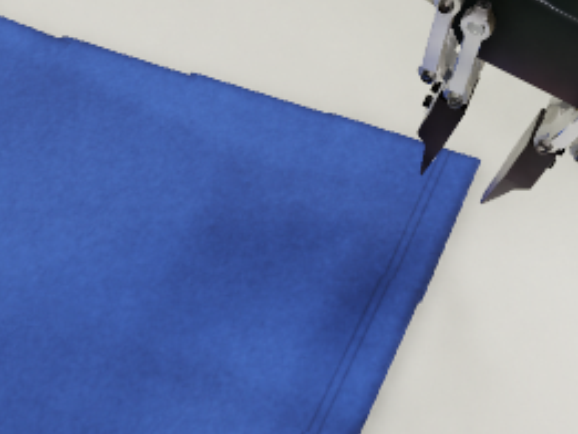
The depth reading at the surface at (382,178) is 51 centimeters.
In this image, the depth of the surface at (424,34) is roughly 57 centimeters.
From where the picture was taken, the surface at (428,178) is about 51 centimeters away.
